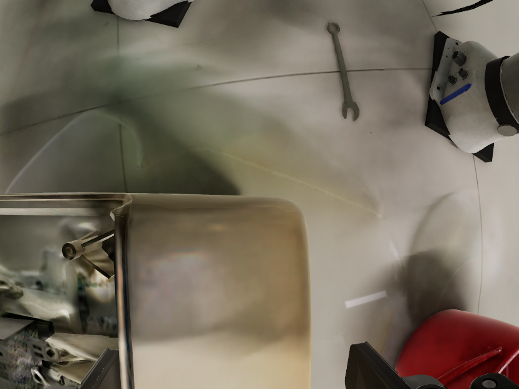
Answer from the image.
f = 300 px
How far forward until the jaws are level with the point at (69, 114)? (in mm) 309 millimetres.
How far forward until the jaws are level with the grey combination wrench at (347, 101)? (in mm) 294 millimetres.
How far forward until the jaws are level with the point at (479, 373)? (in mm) 111 millimetres.
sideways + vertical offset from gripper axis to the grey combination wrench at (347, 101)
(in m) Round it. 0.18 metres to the right, 0.21 metres up.
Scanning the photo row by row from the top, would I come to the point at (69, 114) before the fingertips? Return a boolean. True.
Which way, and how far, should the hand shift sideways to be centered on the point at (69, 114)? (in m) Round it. 0.25 metres to the left.
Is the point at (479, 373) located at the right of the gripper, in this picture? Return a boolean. True
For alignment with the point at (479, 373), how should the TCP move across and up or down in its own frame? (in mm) 311 millimetres to the right, 161 millimetres down.
